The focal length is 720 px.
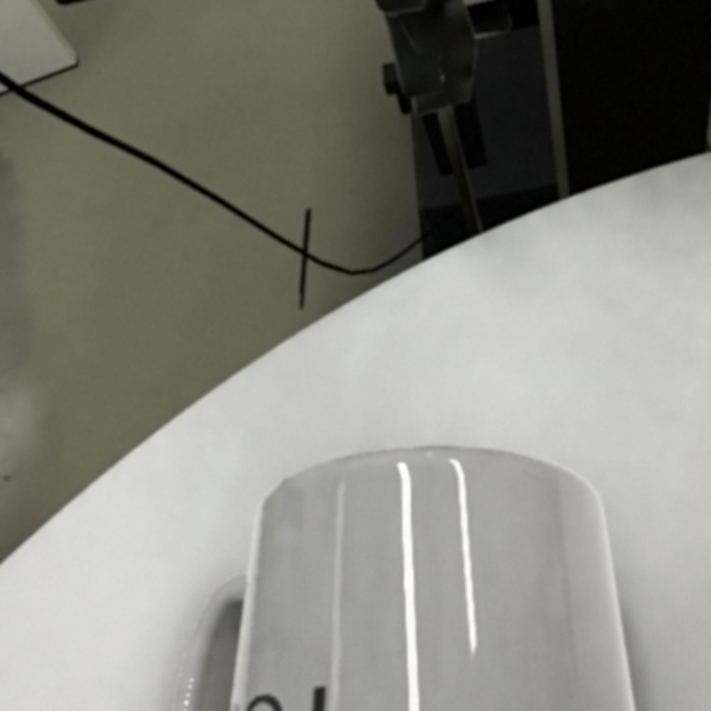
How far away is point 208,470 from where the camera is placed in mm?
253

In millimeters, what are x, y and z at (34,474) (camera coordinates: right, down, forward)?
(-478, 170, 1233)

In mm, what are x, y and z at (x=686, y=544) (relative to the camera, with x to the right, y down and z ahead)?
(93, 51, 193)

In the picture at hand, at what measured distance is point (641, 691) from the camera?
18.2 centimetres

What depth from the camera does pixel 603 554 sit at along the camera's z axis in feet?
0.489

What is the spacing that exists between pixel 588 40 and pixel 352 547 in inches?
10.81

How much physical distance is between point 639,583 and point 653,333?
78 millimetres

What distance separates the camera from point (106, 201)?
4.993ft

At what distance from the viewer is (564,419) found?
221mm

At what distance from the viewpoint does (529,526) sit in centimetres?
13.7

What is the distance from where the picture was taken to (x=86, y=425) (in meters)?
1.250

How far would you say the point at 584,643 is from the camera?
5.21 inches

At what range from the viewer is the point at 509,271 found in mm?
254

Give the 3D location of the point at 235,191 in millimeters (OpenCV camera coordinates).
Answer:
(-219, -332, 1427)
